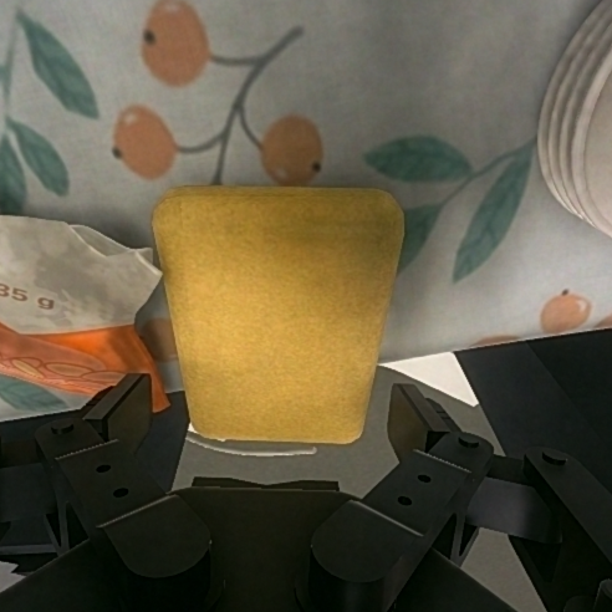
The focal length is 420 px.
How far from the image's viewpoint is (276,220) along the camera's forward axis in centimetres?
11.5

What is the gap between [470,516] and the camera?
103 millimetres

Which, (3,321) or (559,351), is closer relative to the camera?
(3,321)

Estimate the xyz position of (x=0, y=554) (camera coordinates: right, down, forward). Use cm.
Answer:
(-19.9, 16.2, 25.9)

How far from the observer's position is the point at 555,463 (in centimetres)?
9.8

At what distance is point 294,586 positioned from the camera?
0.201 feet

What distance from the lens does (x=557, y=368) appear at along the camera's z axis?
351 mm

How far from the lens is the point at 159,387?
17.0 centimetres

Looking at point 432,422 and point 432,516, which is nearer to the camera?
point 432,516

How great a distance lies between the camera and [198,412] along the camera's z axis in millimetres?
154

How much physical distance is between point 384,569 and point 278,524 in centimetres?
2.5

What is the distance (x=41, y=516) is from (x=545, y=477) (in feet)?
1.017

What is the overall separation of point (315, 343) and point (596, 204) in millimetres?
89

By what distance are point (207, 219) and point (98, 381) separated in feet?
0.286

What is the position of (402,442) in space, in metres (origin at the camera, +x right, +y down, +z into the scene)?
(0.031, 0.044, 0.133)

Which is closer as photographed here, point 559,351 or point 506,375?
point 559,351

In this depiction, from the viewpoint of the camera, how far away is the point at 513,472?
10.3 cm
